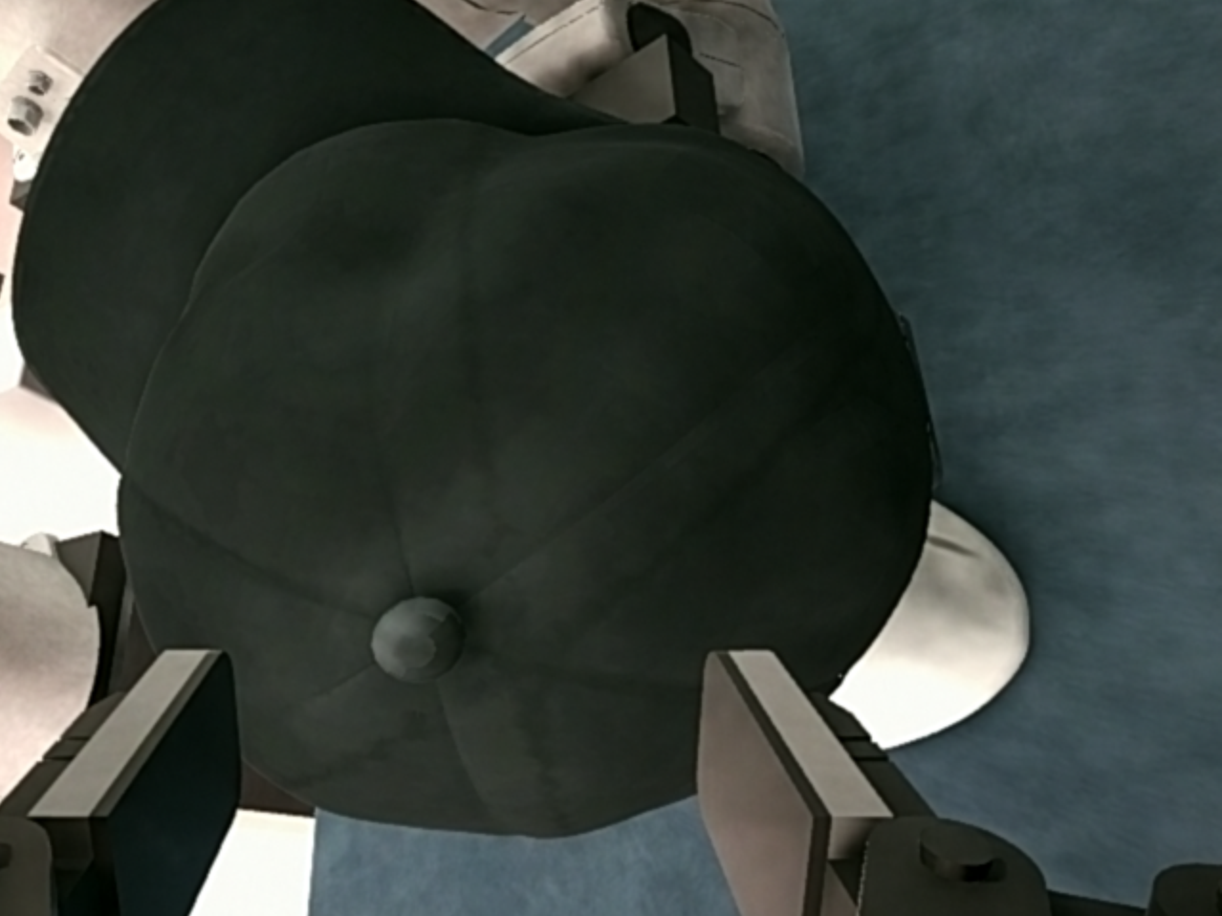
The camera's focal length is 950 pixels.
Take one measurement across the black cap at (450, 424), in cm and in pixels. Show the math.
Real span ~ 16.8 cm
Edge pixels: (285, 791), (593, 109)
Span in pixels = sqrt((593 - 285)**2 + (791 - 109)**2) = 748 px
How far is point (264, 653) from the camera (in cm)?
17.3
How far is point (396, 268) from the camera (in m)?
0.172
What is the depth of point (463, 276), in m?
0.161
